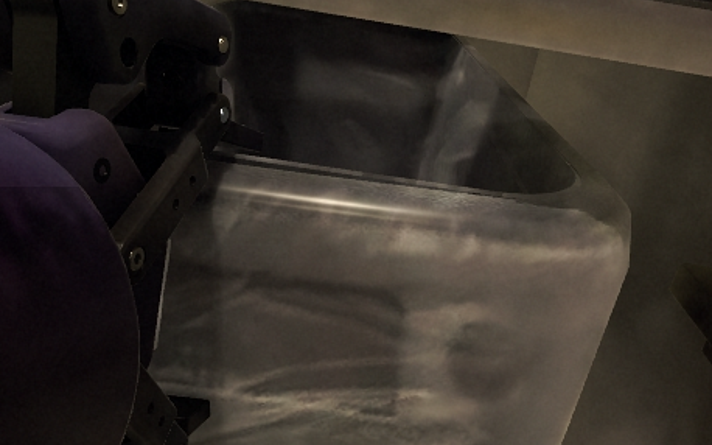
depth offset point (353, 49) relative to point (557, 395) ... 45 centimetres.
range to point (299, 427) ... 19 centimetres.
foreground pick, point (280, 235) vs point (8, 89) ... Point (280, 235).
